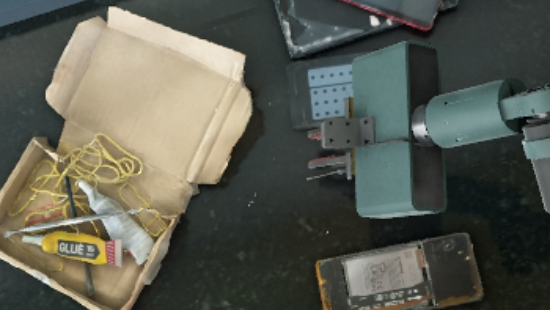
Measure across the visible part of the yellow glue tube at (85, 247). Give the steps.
Real size ≈ 8.6 cm
Edges: (41, 240), (122, 254)
Size in the image = √((122 − 41)² + (254 − 240)²) = 82 px
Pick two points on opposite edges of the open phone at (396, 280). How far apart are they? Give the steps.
Real size ≈ 15.9 cm
Edges: (320, 296), (475, 265)
Size in the image = √((475 − 320)² + (296 − 265)²) = 158 px
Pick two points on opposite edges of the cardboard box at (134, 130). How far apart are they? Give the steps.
Real size ≈ 29.6 cm
Edges: (55, 289), (183, 33)
Size in the image = √((183 − 55)² + (289 − 33)²) = 286 px
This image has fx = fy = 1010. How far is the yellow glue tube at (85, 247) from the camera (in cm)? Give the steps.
Distance from the camera = focal length × real size / size in the image = 1010 × 8.6 / 82 = 105.9 cm
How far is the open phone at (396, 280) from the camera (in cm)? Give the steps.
Distance from the camera = focal length × real size / size in the image = 1010 × 15.9 / 158 = 101.6 cm
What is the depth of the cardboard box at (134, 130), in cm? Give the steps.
Distance from the camera = focal length × real size / size in the image = 1010 × 29.6 / 286 = 104.5 cm
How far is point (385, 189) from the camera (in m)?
0.91
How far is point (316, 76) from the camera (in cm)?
108.2
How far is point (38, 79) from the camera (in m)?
1.11
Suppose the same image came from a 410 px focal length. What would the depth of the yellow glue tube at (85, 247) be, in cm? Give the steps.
Distance from the camera = focal length × real size / size in the image = 410 × 8.6 / 82 = 43.0 cm
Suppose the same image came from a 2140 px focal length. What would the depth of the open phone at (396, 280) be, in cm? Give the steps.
Distance from the camera = focal length × real size / size in the image = 2140 × 15.9 / 158 = 215.4 cm
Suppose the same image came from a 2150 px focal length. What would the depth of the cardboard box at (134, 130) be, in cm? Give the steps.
Distance from the camera = focal length × real size / size in the image = 2150 × 29.6 / 286 = 222.5 cm
